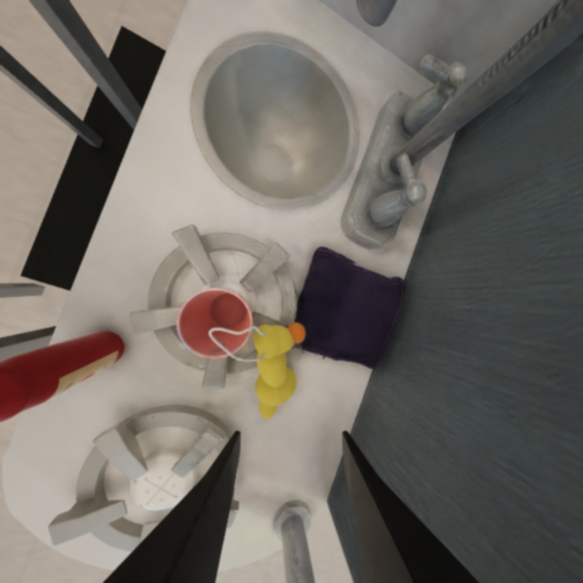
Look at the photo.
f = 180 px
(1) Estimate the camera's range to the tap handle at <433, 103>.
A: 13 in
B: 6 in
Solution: B: 6 in
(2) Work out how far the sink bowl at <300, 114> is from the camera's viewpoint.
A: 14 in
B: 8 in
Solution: B: 8 in
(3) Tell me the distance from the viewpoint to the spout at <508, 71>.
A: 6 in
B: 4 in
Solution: B: 4 in
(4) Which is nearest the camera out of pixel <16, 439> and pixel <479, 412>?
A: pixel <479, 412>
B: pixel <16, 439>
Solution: A: pixel <479, 412>
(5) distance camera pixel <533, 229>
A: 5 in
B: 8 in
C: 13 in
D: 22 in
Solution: A: 5 in
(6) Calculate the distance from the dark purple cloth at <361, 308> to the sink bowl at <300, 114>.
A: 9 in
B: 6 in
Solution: A: 9 in
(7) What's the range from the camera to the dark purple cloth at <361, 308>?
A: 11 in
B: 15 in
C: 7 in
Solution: C: 7 in
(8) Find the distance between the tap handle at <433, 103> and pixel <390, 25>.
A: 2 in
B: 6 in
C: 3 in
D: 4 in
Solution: D: 4 in
